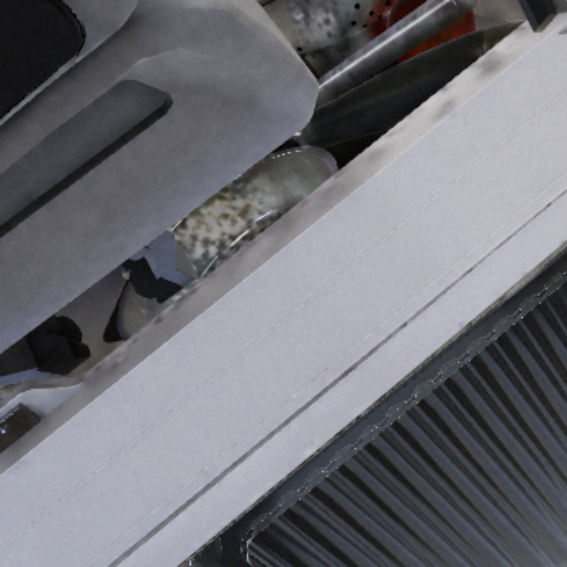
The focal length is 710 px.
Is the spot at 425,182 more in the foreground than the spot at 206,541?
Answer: Yes
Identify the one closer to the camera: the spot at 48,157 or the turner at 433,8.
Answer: spot at 48,157
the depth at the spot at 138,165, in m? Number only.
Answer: 0.171
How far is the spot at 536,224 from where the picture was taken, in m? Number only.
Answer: 0.212
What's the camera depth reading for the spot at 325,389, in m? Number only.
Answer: 0.221
